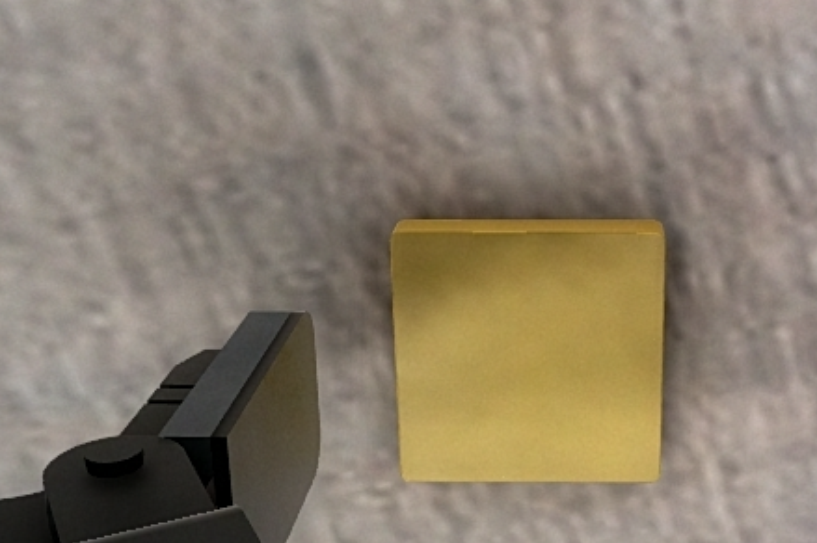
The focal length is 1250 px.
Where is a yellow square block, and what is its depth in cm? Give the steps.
Location: (544, 300)
Endpoints: (395, 351), (662, 351)
Size in the image = 662 − 395 = 267 px
True size ≈ 3.6 cm
Depth = focal length × true size ÷ size in the image = 1250 × 3.6 ÷ 267 = 16.9 cm
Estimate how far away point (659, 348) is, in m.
0.17
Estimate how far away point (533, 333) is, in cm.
16.6
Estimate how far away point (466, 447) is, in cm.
17.1
